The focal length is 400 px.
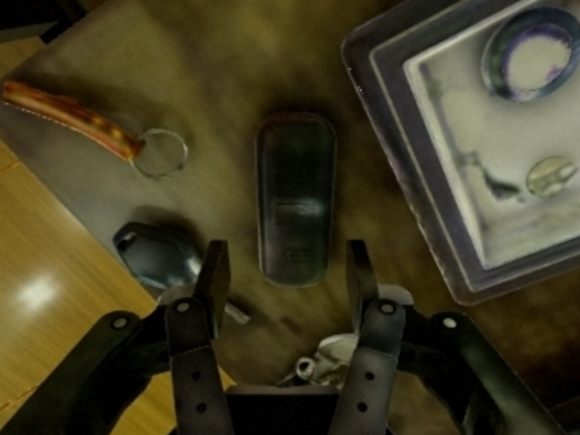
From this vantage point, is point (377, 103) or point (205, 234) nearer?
point (377, 103)

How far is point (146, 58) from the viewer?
0.16 metres

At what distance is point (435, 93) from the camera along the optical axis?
0.536 feet

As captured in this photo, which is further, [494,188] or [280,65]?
[494,188]

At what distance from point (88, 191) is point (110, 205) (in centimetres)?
1.2

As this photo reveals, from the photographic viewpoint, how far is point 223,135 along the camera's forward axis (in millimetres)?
180

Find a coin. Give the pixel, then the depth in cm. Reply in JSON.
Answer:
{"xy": [554, 178], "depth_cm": 18.1}

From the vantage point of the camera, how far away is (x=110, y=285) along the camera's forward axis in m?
1.23

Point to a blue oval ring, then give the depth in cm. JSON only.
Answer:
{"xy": [539, 58], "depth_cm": 14.6}

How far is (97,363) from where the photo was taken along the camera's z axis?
0.11 m

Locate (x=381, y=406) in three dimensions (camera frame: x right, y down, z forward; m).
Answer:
(0.022, 0.045, 0.097)

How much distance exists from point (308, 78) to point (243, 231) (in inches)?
3.35

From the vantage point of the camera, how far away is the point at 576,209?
0.593ft

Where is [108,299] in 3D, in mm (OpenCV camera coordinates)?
(-565, 253, 1261)

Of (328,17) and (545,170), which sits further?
(545,170)

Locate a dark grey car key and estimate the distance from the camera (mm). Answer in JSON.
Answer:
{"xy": [167, 259], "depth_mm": 203}

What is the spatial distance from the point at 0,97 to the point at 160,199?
0.08 metres

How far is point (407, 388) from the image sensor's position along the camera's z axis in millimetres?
272

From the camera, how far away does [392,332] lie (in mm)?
121

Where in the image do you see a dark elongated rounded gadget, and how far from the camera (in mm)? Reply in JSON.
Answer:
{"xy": [305, 178], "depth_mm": 175}

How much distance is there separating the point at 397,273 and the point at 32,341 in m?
1.52
